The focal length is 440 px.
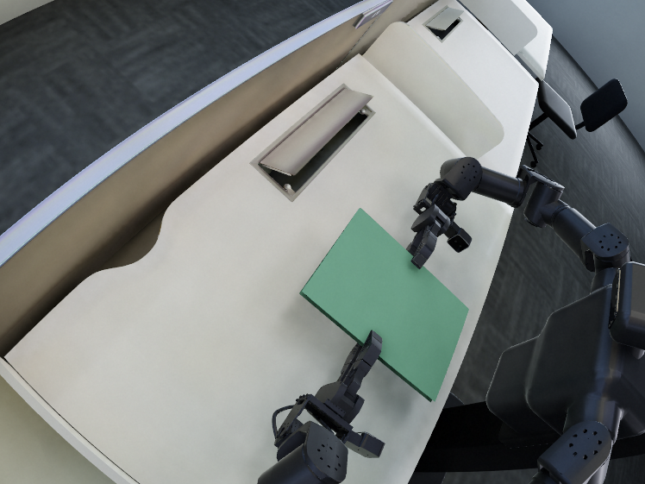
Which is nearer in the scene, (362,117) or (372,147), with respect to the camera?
(372,147)

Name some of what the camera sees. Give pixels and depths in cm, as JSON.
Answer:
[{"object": "green card folder", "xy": [388, 285], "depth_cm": 89.1}]

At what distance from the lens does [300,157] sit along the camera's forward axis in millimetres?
1059

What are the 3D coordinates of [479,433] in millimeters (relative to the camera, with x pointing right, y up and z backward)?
(426, -513, -1060)

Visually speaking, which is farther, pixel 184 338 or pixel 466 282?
pixel 466 282

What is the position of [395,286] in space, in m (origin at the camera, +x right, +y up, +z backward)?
(0.150, -0.091, -0.900)

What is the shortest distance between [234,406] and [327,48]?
932 millimetres

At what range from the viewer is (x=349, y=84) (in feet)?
4.428

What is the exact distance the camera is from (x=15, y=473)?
1.747 ft

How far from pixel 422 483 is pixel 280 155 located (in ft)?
3.963

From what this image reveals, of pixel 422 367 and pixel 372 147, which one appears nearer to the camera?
pixel 422 367

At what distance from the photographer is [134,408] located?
2.267 ft

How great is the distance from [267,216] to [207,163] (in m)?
0.225

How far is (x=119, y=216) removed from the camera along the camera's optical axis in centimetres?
76.3

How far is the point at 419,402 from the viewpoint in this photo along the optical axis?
39.10 inches

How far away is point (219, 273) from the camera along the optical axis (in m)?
0.881

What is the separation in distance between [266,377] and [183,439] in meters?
0.209

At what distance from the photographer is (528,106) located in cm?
216.4
